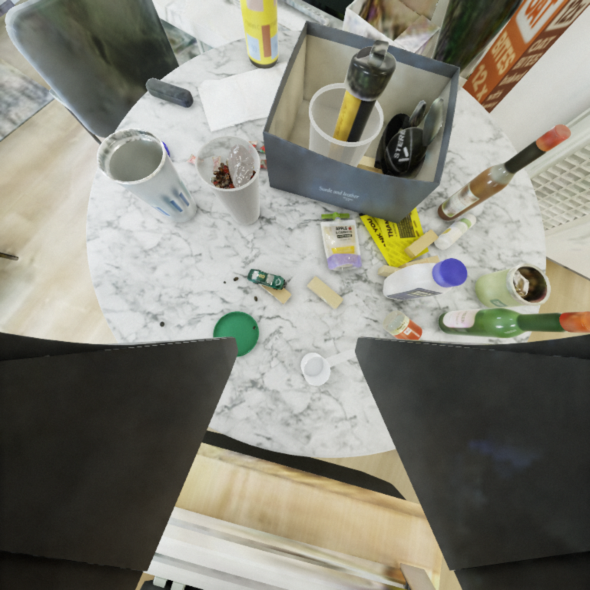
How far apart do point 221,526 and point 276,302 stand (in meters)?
0.333

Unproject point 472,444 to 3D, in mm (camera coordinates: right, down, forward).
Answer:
(38, 32, 37)

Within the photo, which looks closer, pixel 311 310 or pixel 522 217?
pixel 311 310

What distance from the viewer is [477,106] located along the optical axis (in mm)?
481

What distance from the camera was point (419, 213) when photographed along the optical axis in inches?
16.28

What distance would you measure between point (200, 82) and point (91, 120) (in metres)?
0.503

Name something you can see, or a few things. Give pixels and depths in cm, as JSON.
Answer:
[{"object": "dark green toy car", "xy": [253, 274], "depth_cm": 33.6}, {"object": "green sauce bottle", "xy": [482, 326], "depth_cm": 28.4}, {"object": "tumbler", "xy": [150, 160], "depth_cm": 31.1}]

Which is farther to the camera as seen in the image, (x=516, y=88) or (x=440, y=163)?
(x=516, y=88)

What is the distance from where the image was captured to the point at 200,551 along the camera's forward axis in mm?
214

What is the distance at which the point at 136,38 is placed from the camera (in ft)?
1.846

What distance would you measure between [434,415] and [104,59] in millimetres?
1095

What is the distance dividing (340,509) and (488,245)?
0.600 metres

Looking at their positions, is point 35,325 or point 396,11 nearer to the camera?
point 396,11

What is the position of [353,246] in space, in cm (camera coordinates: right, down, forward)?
(12.2, -10.1, 36.3)

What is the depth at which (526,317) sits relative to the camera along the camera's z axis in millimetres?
242

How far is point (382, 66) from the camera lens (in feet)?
0.666

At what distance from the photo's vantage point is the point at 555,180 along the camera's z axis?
78.6cm

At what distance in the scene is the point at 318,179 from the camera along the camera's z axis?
33.8 cm
